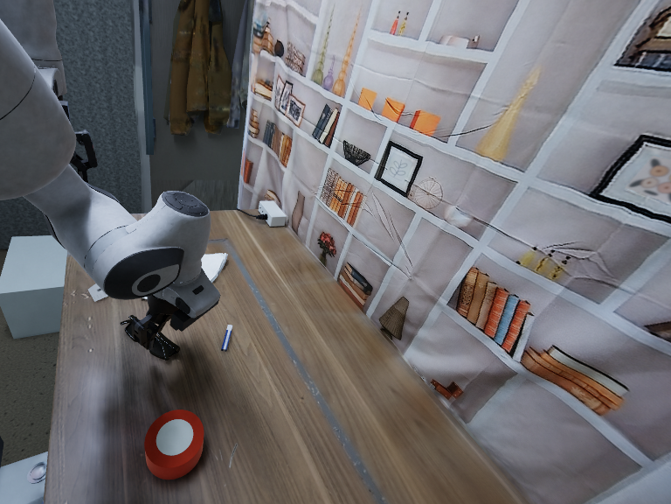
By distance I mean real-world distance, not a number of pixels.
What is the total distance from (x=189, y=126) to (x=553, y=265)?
2087 millimetres

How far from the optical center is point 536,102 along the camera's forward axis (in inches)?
22.81

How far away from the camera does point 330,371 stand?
2.397 feet

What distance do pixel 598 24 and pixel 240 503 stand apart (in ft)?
2.90

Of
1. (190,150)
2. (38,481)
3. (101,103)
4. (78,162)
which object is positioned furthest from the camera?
(190,150)

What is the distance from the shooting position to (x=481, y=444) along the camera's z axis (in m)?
0.70

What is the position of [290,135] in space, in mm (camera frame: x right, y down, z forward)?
(-173, -418, 1120)

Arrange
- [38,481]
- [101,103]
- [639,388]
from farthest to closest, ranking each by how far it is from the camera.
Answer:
[101,103] > [38,481] > [639,388]

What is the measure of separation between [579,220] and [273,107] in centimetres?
102.1

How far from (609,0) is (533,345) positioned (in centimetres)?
52.7

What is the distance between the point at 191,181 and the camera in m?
2.26

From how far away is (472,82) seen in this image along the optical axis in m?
0.65

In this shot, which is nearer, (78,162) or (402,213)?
(78,162)

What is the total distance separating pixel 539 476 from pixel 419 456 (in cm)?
20.4

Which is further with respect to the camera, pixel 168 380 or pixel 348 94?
pixel 348 94

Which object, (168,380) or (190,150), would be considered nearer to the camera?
(168,380)

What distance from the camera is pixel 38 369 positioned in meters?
1.27

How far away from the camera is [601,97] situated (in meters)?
0.52

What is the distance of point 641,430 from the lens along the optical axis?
0.53 meters

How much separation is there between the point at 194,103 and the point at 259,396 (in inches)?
75.48

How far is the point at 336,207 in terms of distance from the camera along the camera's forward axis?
97.9cm

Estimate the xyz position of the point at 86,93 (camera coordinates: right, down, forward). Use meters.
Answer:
(-1.412, -0.897, 1.596)

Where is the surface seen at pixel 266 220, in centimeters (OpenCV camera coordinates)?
(-28.5, -12.5, 121.3)
